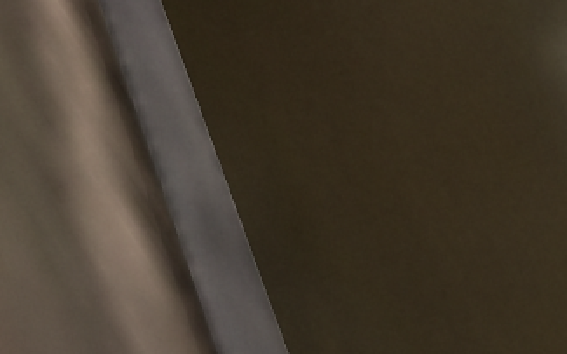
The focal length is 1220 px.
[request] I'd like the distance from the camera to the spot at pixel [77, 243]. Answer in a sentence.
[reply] Seen from the camera, the spot at pixel [77, 243] lies at a depth of 86 millimeters.
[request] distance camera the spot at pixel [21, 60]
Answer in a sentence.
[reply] The picture puts the spot at pixel [21, 60] at a depth of 92 millimeters.
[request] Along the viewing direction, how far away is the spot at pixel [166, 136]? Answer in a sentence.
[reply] The range from the camera to the spot at pixel [166, 136] is 98 millimeters.
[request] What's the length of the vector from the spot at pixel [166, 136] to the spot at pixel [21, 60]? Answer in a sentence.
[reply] The spot at pixel [166, 136] and the spot at pixel [21, 60] are 13 millimeters apart.
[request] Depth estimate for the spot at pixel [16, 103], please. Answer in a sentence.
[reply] The spot at pixel [16, 103] has a depth from the camera of 90 millimeters.
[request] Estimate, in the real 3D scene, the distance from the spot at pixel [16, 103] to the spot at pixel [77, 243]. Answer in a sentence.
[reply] Measured point to point, the spot at pixel [16, 103] and the spot at pixel [77, 243] are 12 millimeters apart.
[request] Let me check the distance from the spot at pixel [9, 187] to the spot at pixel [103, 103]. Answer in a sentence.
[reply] The vector from the spot at pixel [9, 187] to the spot at pixel [103, 103] has a length of 12 millimeters.
